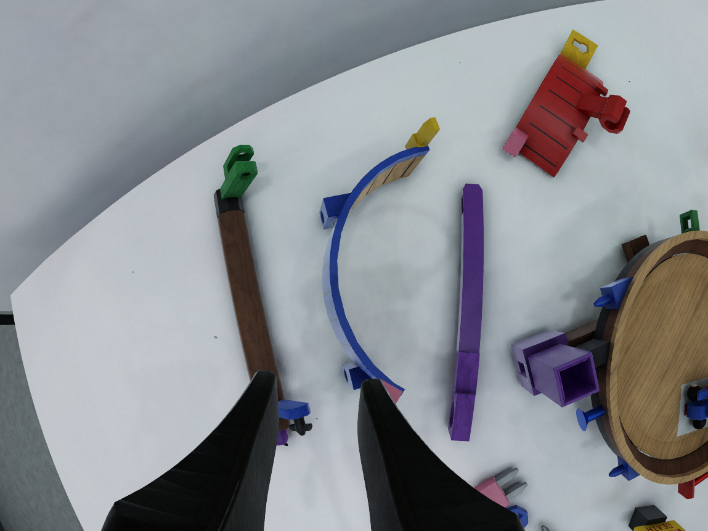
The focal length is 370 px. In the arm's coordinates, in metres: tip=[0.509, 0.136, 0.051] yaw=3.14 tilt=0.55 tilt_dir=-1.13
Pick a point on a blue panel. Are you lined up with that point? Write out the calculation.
Blue panel: pixel (370, 181)
Where the gripper would land: (366, 355)
Error right in the picture: about 0.003 m
Error up in the picture: about 0.115 m
Picture right, in the arm's axes = (cos(yaw), sin(yaw)) = (cos(3.14), sin(3.14)) = (-1.000, 0.002)
Picture up, in the arm's axes = (-sin(yaw), cos(yaw)) = (-0.002, -1.000)
Move = error right * picture right + error up * picture up = 0.003 * (-1.000, 0.002) + 0.115 * (-0.002, -1.000) = (-0.003, -0.115) m
Target = tip + move = (0.509, 0.136) + (-0.003, -0.115) = (0.506, 0.021) m
Length of the move = sqrt((-0.003)^2 + (-0.115)^2) = 0.115 m
Lined up (within 0.02 m)? 0.115 >= 0.02, so no
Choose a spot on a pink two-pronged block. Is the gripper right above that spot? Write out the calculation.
Pink two-pronged block: pixel (503, 499)
Where the gripper would land: (366, 355)
Error right in the picture: about 0.113 m
Error up in the picture: about -0.134 m
Picture right, in the arm's axes = (cos(yaw), sin(yaw)) = (cos(3.14), sin(3.14)) = (-1.000, 0.002)
Picture up, in the arm's axes = (-sin(yaw), cos(yaw)) = (-0.002, -1.000)
Move = error right * picture right + error up * picture up = 0.113 * (-1.000, 0.002) + (-0.134) * (-0.002, -1.000) = (-0.113, 0.134) m
Target = tip + move = (0.509, 0.136) + (-0.113, 0.134) = (0.396, 0.270) m
Length of the move = sqrt((-0.113)^2 + 0.134^2) = 0.175 m
Lined up (within 0.02 m)? 0.175 >= 0.02, so no
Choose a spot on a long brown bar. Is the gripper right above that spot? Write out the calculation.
Long brown bar: pixel (239, 281)
Where the gripper would land: (366, 355)
Error right in the picture: about -0.113 m
Error up in the picture: about 0.052 m
Picture right, in the arm's axes = (cos(yaw), sin(yaw)) = (cos(3.14), sin(3.14)) = (-1.000, 0.002)
Picture up, in the arm's axes = (-sin(yaw), cos(yaw)) = (-0.002, -1.000)
Move = error right * picture right + error up * picture up = -0.113 * (-1.000, 0.002) + 0.052 * (-0.002, -1.000) = (0.113, -0.052) m
Target = tip + move = (0.509, 0.136) + (0.113, -0.052) = (0.622, 0.084) m
Length of the move = sqrt(0.113^2 + (-0.052)^2) = 0.124 m
Lined up (within 0.02 m)? 0.124 >= 0.02, so no
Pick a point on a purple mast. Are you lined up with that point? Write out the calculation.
Purple mast: pixel (472, 258)
Where the gripper would land: (366, 355)
Error right in the picture: about 0.075 m
Error up in the picture: about 0.066 m
Picture right, in the arm's axes = (cos(yaw), sin(yaw)) = (cos(3.14), sin(3.14)) = (-1.000, 0.002)
Picture up, in the arm's axes = (-sin(yaw), cos(yaw)) = (-0.002, -1.000)
Move = error right * picture right + error up * picture up = 0.075 * (-1.000, 0.002) + 0.066 * (-0.002, -1.000) = (-0.075, -0.066) m
Target = tip + move = (0.509, 0.136) + (-0.075, -0.066) = (0.434, 0.070) m
Length of the move = sqrt((-0.075)^2 + (-0.066)^2) = 0.100 m
Lined up (within 0.02 m)? 0.100 >= 0.02, so no
